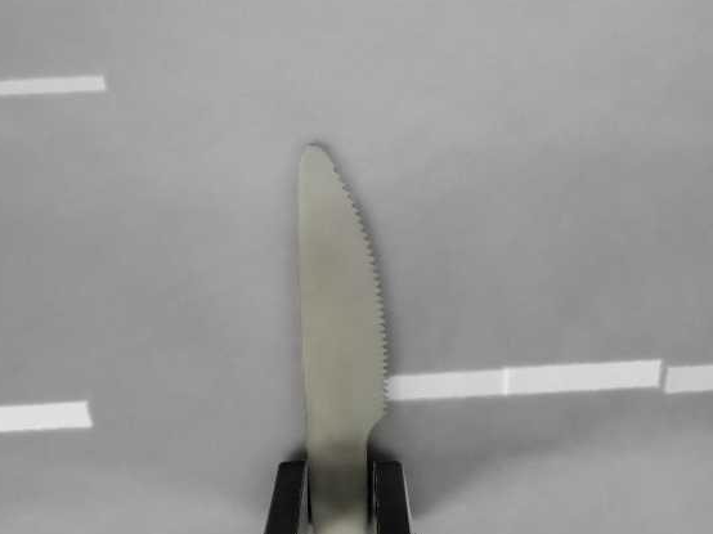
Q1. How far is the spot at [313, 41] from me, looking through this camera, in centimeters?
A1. 9.7 centimeters

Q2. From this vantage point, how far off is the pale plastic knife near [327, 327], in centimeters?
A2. 11.2 centimeters

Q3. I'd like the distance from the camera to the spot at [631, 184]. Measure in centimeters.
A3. 10.5 centimeters

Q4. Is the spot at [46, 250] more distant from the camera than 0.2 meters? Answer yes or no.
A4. no

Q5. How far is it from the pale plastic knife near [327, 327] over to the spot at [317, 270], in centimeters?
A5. 1.2 centimeters

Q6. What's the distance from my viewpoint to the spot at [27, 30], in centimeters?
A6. 9.6 centimeters

